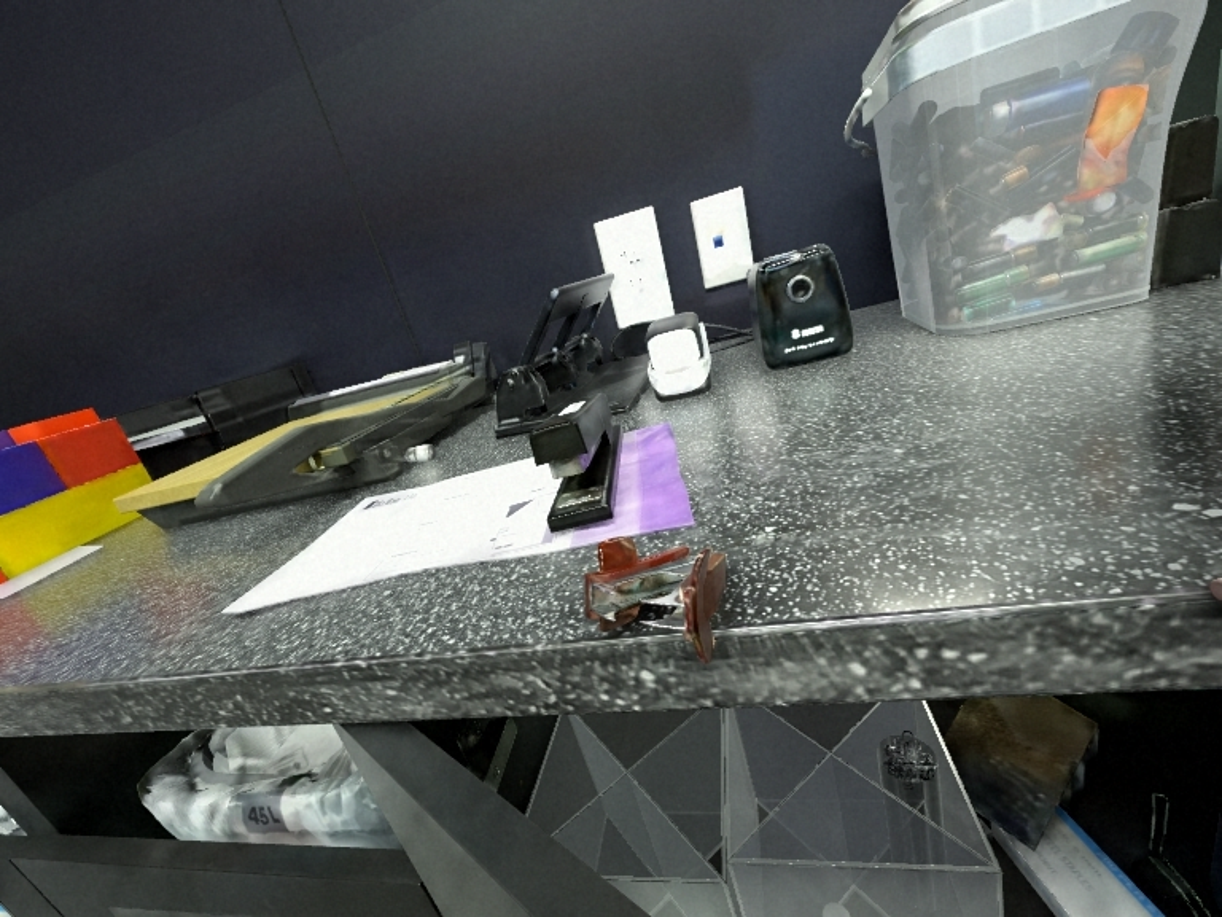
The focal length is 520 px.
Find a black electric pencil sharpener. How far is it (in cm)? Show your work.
Position in the image: (799, 327)
Endpoints: (784, 253), (811, 362)
Span in pixels = √((811 - 784)² + (362 - 253)²) = 112 px
Physical span ≈ 10.3 cm
Distance = focal length · physical span / span in pixels = 520 · 10.3 / 112 = 47.8 cm
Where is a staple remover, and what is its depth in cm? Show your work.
Position in the image: (677, 573)
Endpoints: (584, 580), (717, 607)
Span in pixels = √((717 - 584)² + (607 - 580)²) = 136 px
Physical span ≈ 4.9 cm
Distance = focal length · physical span / span in pixels = 520 · 4.9 / 136 = 18.7 cm
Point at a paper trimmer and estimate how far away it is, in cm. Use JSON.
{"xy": [334, 456], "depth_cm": 46.9}
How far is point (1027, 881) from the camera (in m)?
0.398
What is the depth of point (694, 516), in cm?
27.2
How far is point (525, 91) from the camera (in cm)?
67.5
